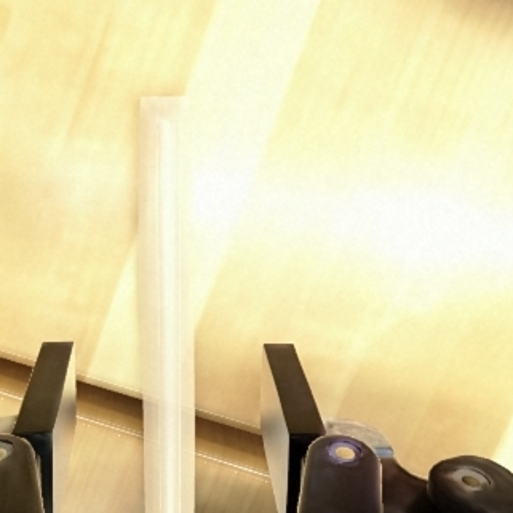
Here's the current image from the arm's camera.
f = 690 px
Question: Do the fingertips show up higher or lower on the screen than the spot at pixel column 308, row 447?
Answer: higher

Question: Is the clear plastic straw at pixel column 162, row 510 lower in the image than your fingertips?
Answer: yes

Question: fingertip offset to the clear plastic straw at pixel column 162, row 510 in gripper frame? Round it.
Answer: left 0 cm, down 7 cm, forward 4 cm

